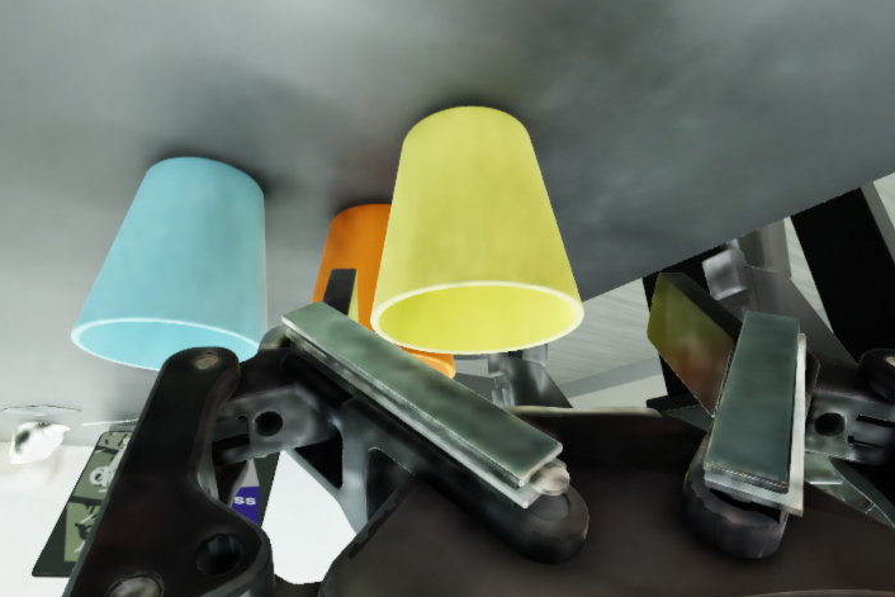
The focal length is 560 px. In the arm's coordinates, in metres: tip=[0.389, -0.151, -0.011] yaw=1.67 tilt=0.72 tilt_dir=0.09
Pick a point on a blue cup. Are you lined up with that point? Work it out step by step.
Blue cup: pixel (159, 265)
Spot straight below the gripper: (496, 268)
Gap right in the picture: about -0.124 m
Gap up in the picture: about -0.040 m
Picture right, in the arm's axes = (cos(yaw), sin(yaw)) = (cos(1.67), sin(1.67)) = (-0.099, 0.995)
Picture up, in the arm's axes = (-sin(yaw), cos(yaw)) = (-0.995, -0.099)
Move = gap right * picture right + gap up * picture up = -0.124 * (-0.099, 0.995) + (-0.040) * (-0.995, -0.099) = (0.052, -0.119) m
Target = tip + move = (0.389, -0.151) + (0.052, -0.119) = (0.441, -0.270) m
Distance to move = sqrt(0.052^2 + (-0.119)^2) = 0.130 m
Lined up (within 0.02 m)? 0.130 >= 0.02, so no
